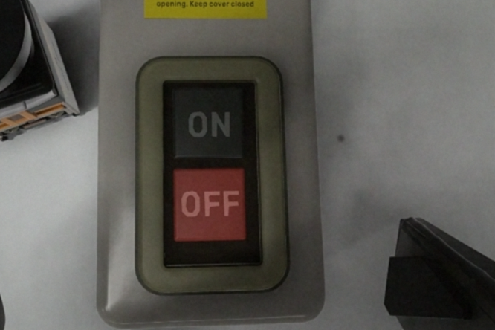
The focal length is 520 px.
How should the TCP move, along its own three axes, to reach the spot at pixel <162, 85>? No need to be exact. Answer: The gripper should go 1 centimeter left, 3 centimeters up and 2 centimeters forward.
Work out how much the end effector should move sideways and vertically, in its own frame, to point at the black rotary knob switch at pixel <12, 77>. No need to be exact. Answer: It's 4 centimeters left and 4 centimeters up.
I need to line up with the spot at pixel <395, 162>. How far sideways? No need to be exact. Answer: From here, 7 centimeters right.
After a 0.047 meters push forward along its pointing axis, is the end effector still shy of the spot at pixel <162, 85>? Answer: No.
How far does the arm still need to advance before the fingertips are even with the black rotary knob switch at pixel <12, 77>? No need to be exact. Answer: 2 centimeters forward.
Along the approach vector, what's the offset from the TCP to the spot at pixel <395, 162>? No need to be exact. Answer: 6 centimeters from the fingertips.
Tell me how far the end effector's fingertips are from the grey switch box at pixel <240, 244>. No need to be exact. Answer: It measures 1 centimeter.
